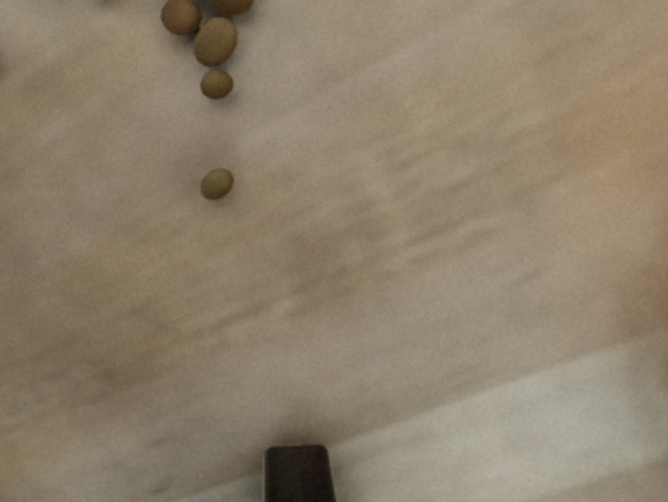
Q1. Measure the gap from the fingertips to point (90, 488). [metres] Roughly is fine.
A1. around 0.04 metres

